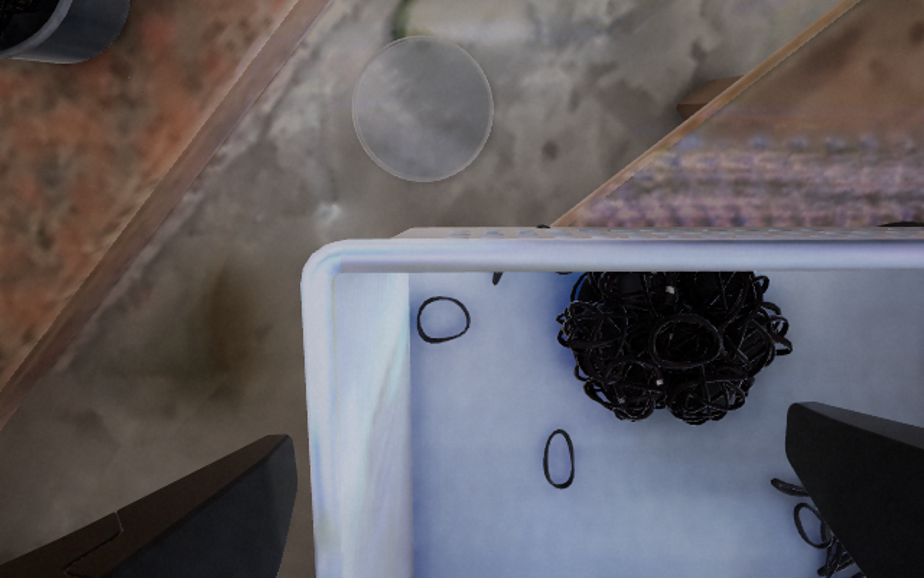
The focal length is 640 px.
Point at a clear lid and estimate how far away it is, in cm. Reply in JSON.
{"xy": [435, 132], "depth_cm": 37.3}
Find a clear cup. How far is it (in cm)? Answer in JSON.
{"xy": [83, 23], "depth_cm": 26.1}
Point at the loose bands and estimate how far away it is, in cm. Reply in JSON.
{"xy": [833, 568], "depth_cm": 25.4}
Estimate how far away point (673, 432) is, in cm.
24.5
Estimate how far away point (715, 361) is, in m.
0.214
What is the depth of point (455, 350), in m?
0.238
